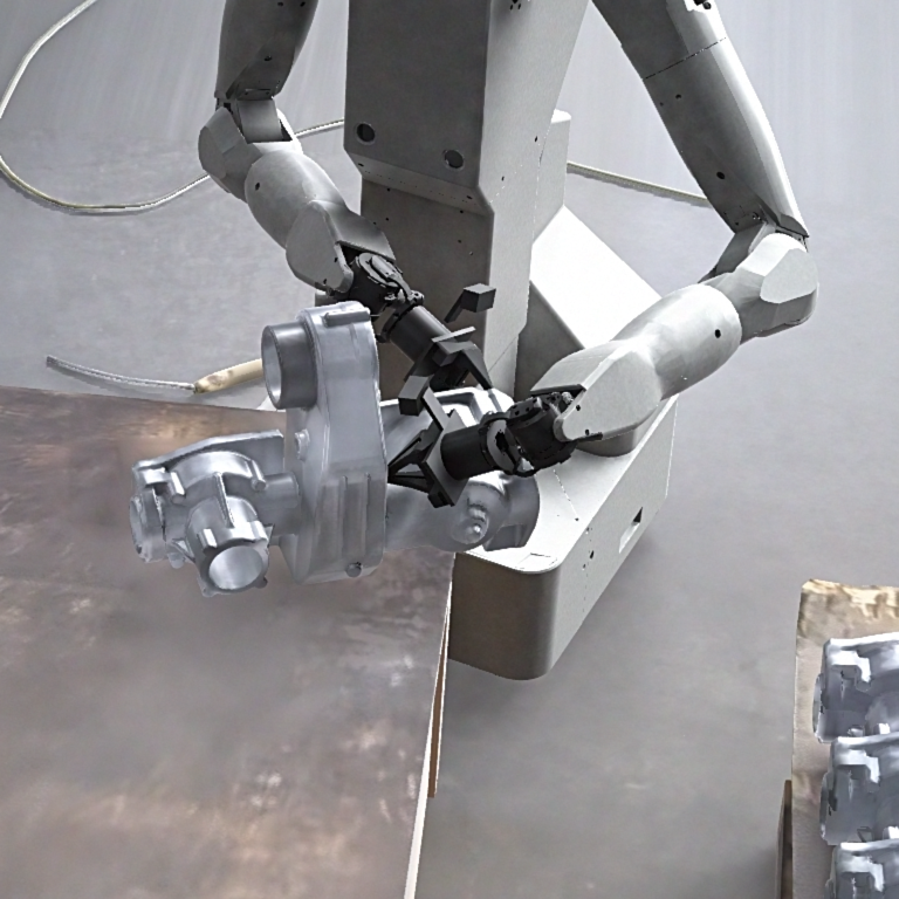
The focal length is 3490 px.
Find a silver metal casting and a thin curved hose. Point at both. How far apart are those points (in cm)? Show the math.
Silver metal casting: at (224, 489), depth: about 398.2 cm
Thin curved hose: at (122, 207), depth: about 556.6 cm
Gap in the image plane: about 50.6 cm
Depth gap = 556.6 - 398.2 = 158.4 cm
Straight-line distance = sqrt(gap in the image plane^2 + depth gap^2) = sqrt(50.6^2 + 158.4^2) = 166.3 cm
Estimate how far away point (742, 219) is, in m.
4.178
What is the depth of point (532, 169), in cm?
446.1
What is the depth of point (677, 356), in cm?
398.6
